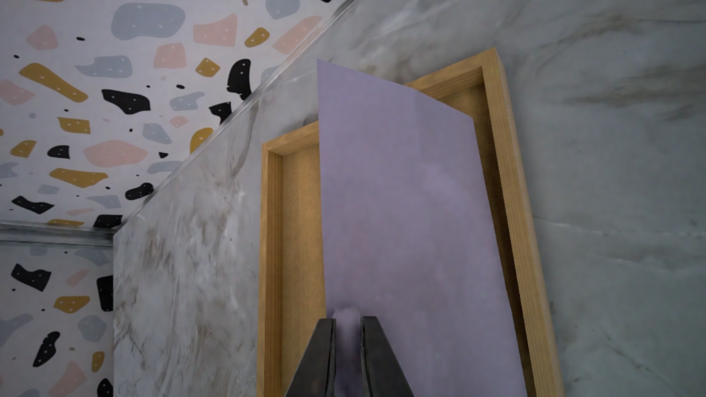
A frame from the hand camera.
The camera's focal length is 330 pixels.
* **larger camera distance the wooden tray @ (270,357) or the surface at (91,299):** the surface at (91,299)
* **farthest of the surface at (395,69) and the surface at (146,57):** the surface at (146,57)
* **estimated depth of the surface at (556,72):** 182 mm
